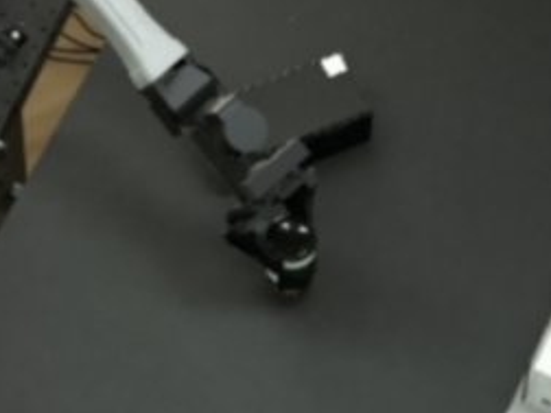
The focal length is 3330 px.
Prompt: i need the depth for the black box @ [335, 143]
Answer in feet.
Response: 14.1

Prompt: What's the distance from my viewpoint to the surface at [528, 149]? Answer in feet.
Response: 14.3

Prompt: From where this photo was taken, how far away is the surface at [440, 350]? Answer in feet.
Response: 13.8

Prompt: Tell me how far into the scene the surface at [182, 143] sits, measured from the camera. Answer in feet.
Response: 14.2

